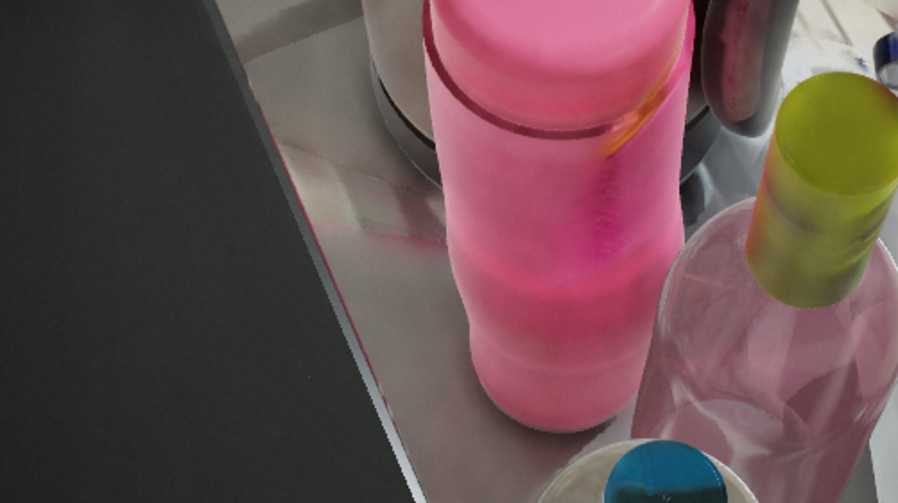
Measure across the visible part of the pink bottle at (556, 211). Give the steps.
Physical span: about 7.5 cm
Edges: (446, 208), (682, 216)
Span in the image = sqrt((682 - 446)^2 + (216 - 208)^2) = 236 px
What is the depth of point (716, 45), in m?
0.616
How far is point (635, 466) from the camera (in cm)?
42.2
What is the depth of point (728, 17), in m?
0.598
